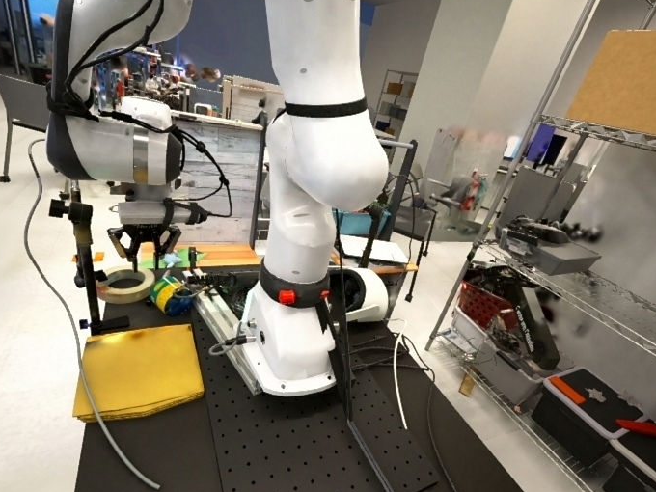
### Which one's nearer, pixel (590, 2) or the tin at (162, 295)?
the tin at (162, 295)

### What depth does the camera see pixel (257, 195) at?
approx. 1236 mm

### depth from camera for pixel (347, 304)
approx. 846 mm

### please estimate depth for pixel (124, 386)
approx. 505 mm

### At what distance from the camera does pixel (285, 432) appear?
approx. 503 mm

### Range to pixel (176, 372)?
approx. 546 mm

### How far away does pixel (56, 354) sit from the point where this was shot?
approx. 1355 mm

### Measure the straight-line distance from pixel (257, 195) to the tin at (162, 295).
approx. 651 mm

